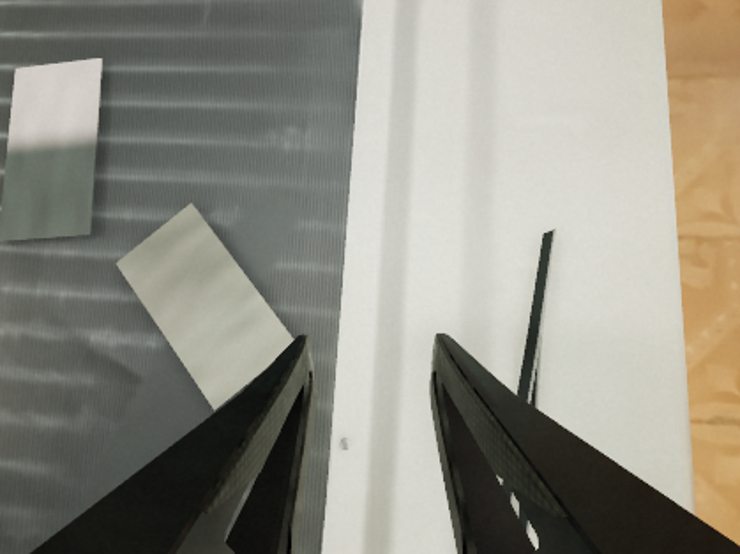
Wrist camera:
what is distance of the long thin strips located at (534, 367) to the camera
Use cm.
12.3

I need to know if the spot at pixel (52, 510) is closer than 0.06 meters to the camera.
No.

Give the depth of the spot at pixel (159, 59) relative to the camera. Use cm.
16.1

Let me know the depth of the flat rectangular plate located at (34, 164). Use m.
0.149

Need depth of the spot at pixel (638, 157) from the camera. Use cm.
14.2

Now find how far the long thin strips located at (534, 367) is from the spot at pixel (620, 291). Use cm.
5.3

